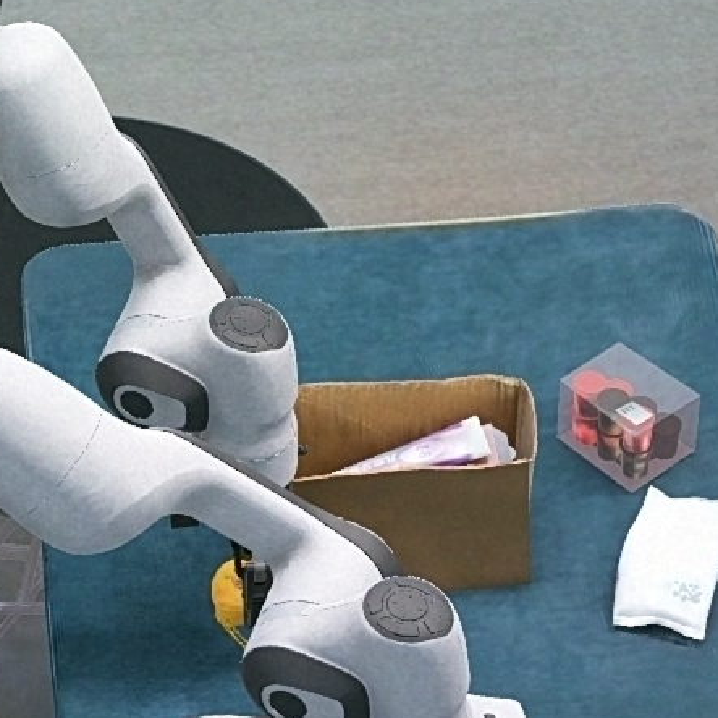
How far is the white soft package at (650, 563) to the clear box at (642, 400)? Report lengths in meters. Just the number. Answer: 0.19
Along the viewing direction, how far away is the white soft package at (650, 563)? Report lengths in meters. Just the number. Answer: 4.49
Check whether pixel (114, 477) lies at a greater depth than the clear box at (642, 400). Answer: nope
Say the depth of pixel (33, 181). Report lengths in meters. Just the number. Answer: 4.09
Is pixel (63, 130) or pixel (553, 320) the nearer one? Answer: pixel (63, 130)
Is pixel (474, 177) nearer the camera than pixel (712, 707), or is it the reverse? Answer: pixel (712, 707)
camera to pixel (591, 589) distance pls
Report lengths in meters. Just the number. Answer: 4.52
